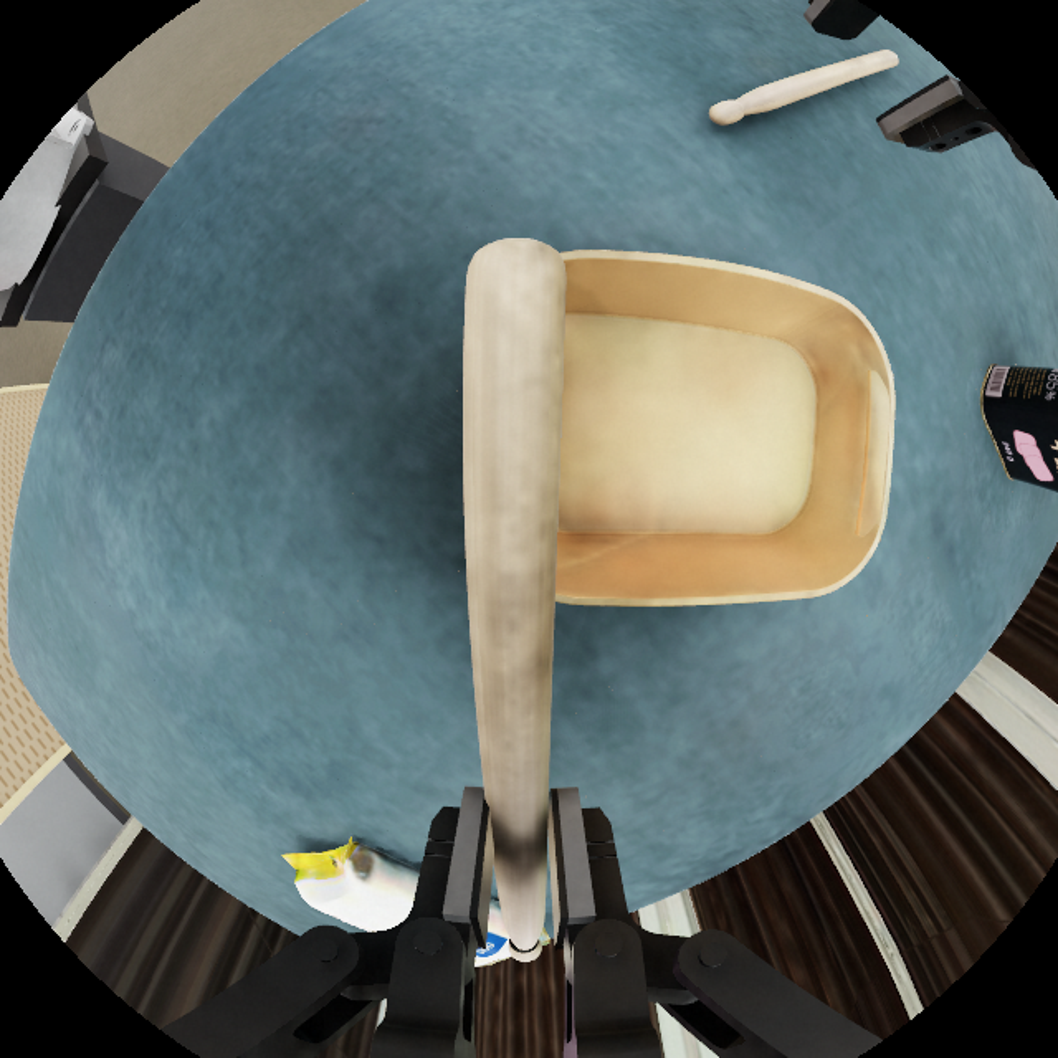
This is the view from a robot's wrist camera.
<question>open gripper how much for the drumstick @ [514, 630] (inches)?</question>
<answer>About 0.6 in.</answer>
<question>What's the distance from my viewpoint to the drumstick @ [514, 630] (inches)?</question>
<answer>About 2.6 in from the camera.</answer>
